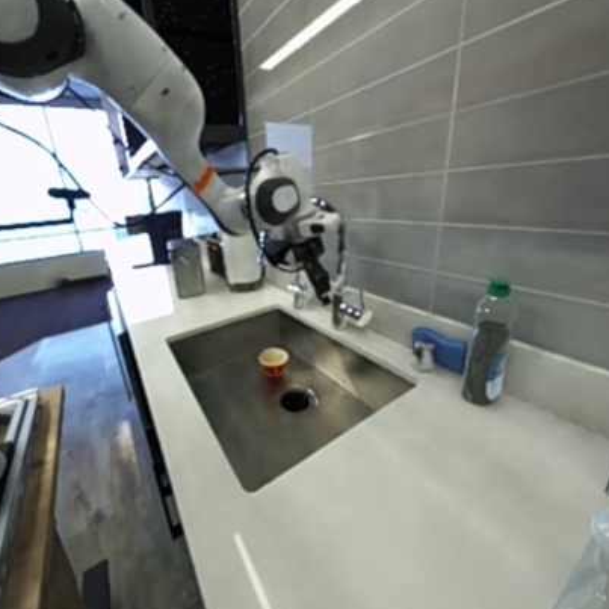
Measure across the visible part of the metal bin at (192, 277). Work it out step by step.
Actual span ≈ 25.8 cm
Edges: (182, 239), (193, 297)
Apparent span = √((193 - 182)² + (297 - 239)²) = 59 px
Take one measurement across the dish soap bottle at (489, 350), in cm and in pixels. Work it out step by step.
Actual span ≈ 6.8 cm
Edges: (468, 347), (507, 354)
Apparent span = √((507 - 468)² + (354 - 347)²) = 40 px
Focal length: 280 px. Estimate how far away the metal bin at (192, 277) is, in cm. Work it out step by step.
Distance = focal length × actual span / apparent span = 280 × 25.8 / 59 = 122.4 cm
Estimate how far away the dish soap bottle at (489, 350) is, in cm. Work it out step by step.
Distance = focal length × actual span / apparent span = 280 × 6.8 / 40 = 47.6 cm
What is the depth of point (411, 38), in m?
0.554
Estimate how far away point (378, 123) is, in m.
0.652
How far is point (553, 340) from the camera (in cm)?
46.8
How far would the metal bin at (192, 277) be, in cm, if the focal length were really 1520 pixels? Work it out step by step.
Distance = focal length × actual span / apparent span = 1520 × 25.8 / 59 = 664.7 cm
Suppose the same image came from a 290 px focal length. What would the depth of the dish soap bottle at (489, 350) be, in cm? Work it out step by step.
Distance = focal length × actual span / apparent span = 290 × 6.8 / 40 = 49.3 cm
